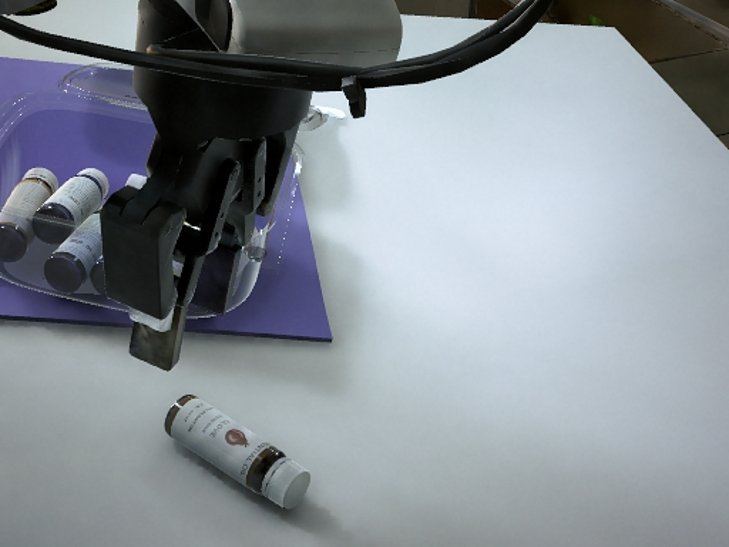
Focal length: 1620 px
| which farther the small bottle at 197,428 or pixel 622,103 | Pixel 622,103. |
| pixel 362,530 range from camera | 783 mm. |
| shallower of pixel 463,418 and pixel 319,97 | Pixel 463,418. |
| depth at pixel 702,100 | 2535 mm. |
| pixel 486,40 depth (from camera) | 508 mm. |
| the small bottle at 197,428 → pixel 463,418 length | 158 mm. |
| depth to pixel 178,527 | 761 mm. |
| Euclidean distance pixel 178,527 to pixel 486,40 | 341 mm. |
